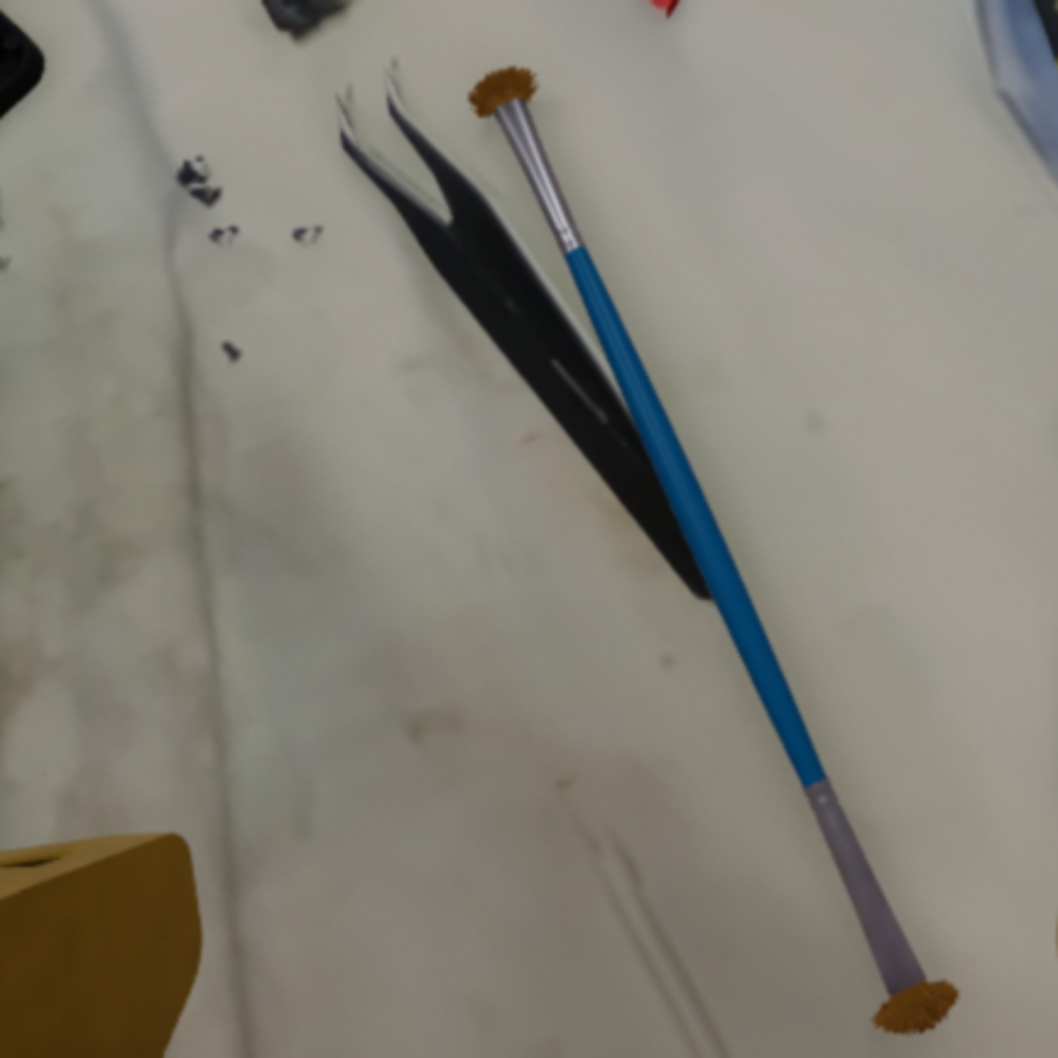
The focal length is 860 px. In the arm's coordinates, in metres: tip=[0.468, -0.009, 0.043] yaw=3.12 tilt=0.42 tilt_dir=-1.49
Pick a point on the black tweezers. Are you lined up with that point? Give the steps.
Black tweezers: pixel (615, 451)
Going straight down, the gripper lands at: (659, 793)
Error right in the image ≈ -0.007 m
Error up in the image ≈ 0.057 m
Image right, in the arm's axes = (cos(yaw), sin(yaw)) = (cos(3.12), sin(3.12)) = (-1.000, 0.022)
Image up, in the arm's axes = (-sin(yaw), cos(yaw)) = (-0.022, -1.000)
Move = error right × image right + error up × image up = -0.007 × (-1.000, 0.022) + 0.057 × (-0.022, -1.000) = (0.006, -0.057) m
Goal = tip + move = (0.468, -0.009) + (0.006, -0.057) = (0.474, -0.066) m
Distance to move = √(0.006² + (-0.057)²) = 0.057 m
Lined up (within 0.02 m)? 0.057 ≥ 0.02, so no
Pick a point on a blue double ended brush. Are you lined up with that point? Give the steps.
Blue double ended brush: pixel (505, 94)
Going straight down, the gripper lands at: (659, 793)
Error right in the image ≈ -0.028 m
Error up in the image ≈ 0.122 m
Image right, in the arm's axes = (cos(yaw), sin(yaw)) = (cos(3.12), sin(3.12)) = (-1.000, 0.022)
Image up, in the arm's axes = (-sin(yaw), cos(yaw)) = (-0.022, -1.000)
Move = error right × image right + error up × image up = -0.028 × (-1.000, 0.022) + 0.122 × (-0.022, -1.000) = (0.025, -0.123) m
Goal = tip + move = (0.468, -0.009) + (0.025, -0.123) = (0.493, -0.132) m
Distance to move = √(0.025² + (-0.123)²) = 0.126 m
Lined up (within 0.02 m)? 0.126 ≥ 0.02, so no
